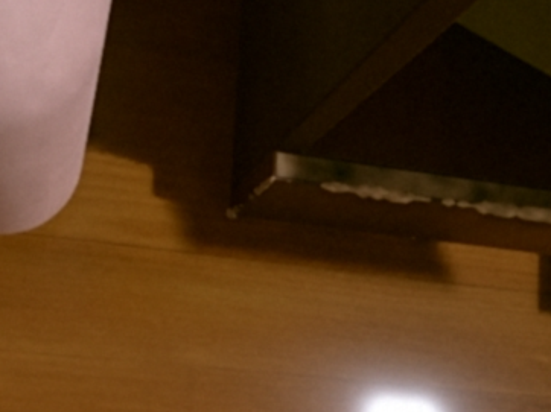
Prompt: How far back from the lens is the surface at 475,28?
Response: The camera is separated from the surface at 475,28 by 39.2 cm.

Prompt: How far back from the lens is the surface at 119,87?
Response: The camera is separated from the surface at 119,87 by 40.1 cm.

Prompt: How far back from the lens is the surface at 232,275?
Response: The camera is separated from the surface at 232,275 by 39.5 cm.

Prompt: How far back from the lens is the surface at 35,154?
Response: The camera is separated from the surface at 35,154 by 21.9 cm.

